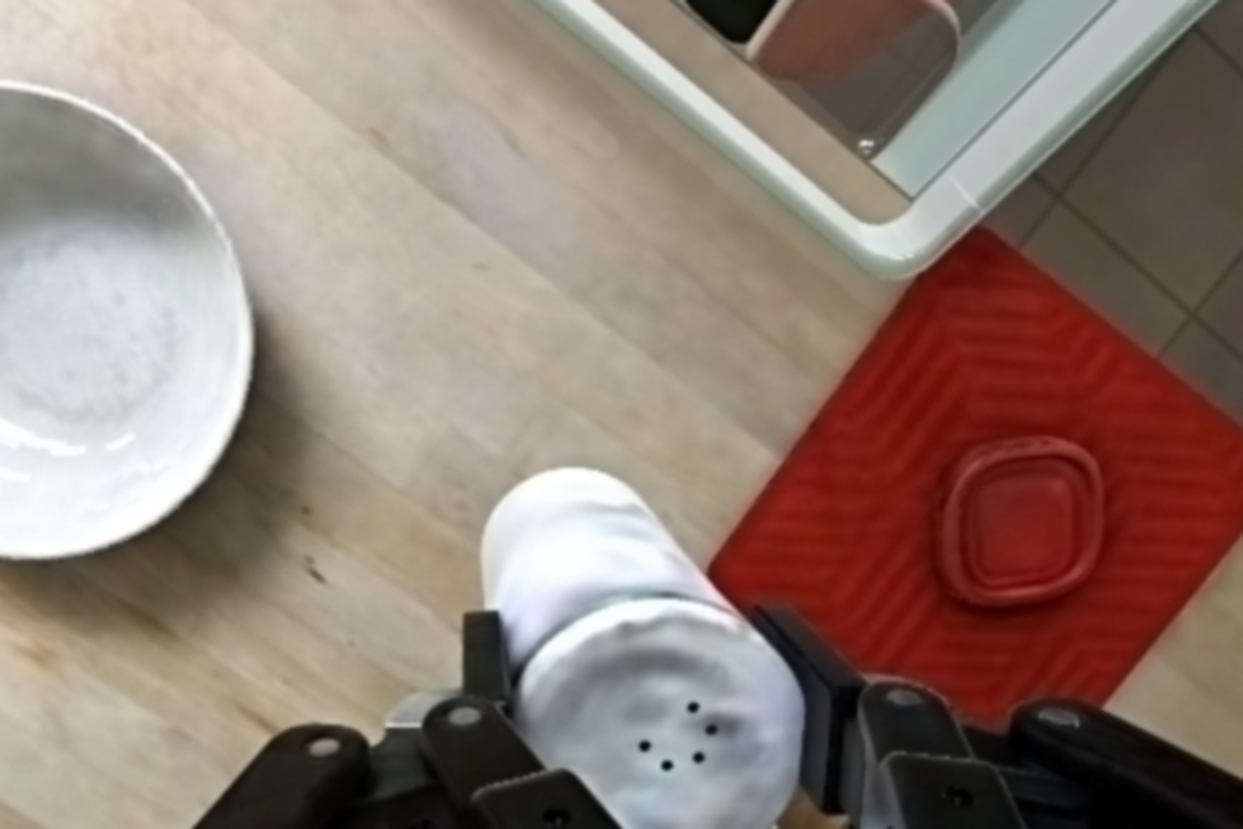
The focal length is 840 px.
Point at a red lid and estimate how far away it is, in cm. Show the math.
Position in the image: (1011, 551)
Edges: (930, 521), (1102, 521)
Size in the image = 1102 - 930 = 172 px
Physical size ≈ 6.8 cm
Distance from the camera = focal length * physical size / size in the image = 840 * 6.8 / 172 = 33.2 cm
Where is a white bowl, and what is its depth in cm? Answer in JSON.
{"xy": [54, 374], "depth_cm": 30.3}
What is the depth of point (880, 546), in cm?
34.6
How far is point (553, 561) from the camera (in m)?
0.17
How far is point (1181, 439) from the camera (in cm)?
34.8
